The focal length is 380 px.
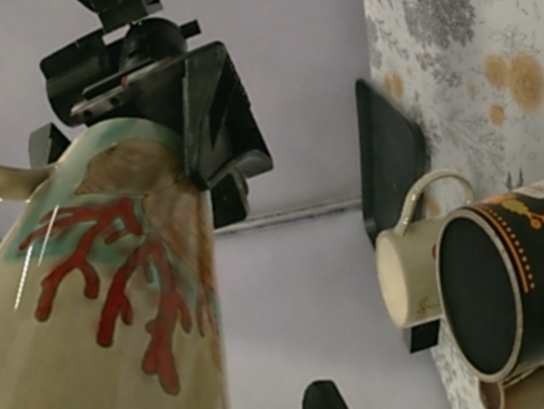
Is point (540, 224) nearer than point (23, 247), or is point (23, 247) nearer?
point (23, 247)

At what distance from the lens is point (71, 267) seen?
8.2 cm

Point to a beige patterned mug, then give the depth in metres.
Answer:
(80,358), 0.065 metres

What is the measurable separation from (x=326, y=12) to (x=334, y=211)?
0.437m

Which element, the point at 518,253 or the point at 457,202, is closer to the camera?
the point at 518,253

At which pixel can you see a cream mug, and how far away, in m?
[403,300], 0.345 m

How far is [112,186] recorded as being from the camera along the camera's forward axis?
11.3 centimetres

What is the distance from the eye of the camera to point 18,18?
513 mm

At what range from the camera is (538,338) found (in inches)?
5.67

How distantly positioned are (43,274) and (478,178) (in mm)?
387

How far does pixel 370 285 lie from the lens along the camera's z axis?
0.704 metres

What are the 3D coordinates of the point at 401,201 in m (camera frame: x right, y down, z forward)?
(0.217, -0.003, 0.611)

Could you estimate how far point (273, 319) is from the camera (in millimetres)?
681

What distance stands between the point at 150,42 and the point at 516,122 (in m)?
0.301

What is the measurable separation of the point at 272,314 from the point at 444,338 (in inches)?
12.49

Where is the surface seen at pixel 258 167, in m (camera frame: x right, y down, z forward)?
(-0.009, -0.024, 0.247)

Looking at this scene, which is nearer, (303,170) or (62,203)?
(62,203)

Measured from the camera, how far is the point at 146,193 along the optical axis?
0.117m

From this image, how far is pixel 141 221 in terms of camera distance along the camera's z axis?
106mm
